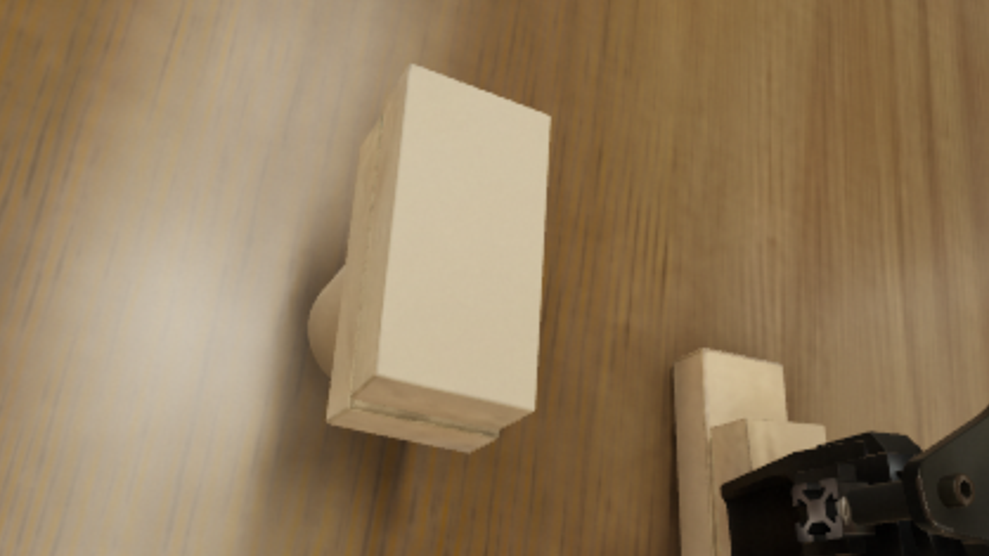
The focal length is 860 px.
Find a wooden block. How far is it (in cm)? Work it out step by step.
Pixel: (448, 147)
Opposite edges: (440, 418), (478, 90)
Apparent size = √((478 − 440)² + (418 − 90)²) = 330 px
Actual size ≈ 6.2 cm
Depth = focal length × actual size / apparent size = 860 × 6.2 / 330 = 16.2 cm
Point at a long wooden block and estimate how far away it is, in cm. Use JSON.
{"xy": [748, 389], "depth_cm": 23.9}
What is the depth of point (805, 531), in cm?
15.1
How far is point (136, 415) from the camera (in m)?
0.17
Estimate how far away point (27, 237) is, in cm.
17.2
